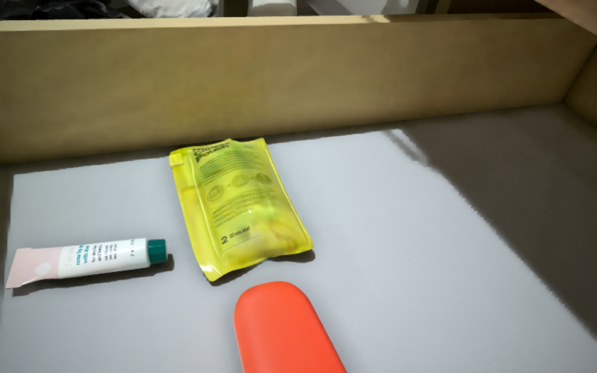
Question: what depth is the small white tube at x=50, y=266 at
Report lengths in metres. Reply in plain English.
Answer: Measured from the camera, the small white tube at x=50, y=266 is 0.205 m away.

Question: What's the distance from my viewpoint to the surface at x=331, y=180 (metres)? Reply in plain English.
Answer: The depth at the surface at x=331, y=180 is 0.290 m.

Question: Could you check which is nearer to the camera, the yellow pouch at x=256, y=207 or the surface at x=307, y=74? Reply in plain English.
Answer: Comparing how far the yellow pouch at x=256, y=207 and the surface at x=307, y=74 are from the camera, the nearer is the yellow pouch at x=256, y=207.

